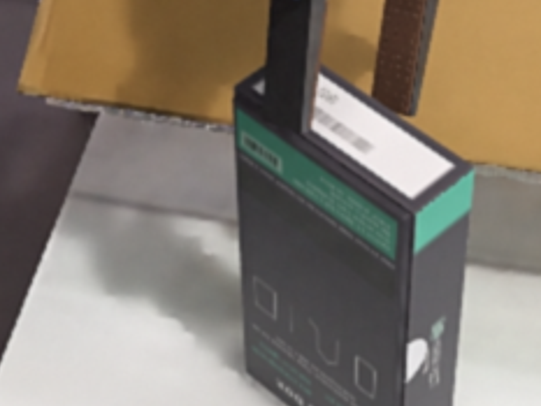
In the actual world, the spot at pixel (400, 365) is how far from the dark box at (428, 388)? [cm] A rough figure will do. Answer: 4 cm.
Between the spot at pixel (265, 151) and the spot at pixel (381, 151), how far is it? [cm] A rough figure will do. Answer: 6 cm.
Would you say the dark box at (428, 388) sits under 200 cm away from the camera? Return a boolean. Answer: True
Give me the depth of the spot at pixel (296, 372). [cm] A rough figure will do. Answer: 90 cm.
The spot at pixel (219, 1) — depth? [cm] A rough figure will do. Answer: 93 cm.
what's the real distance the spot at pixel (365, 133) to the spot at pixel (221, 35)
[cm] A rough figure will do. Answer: 17 cm.
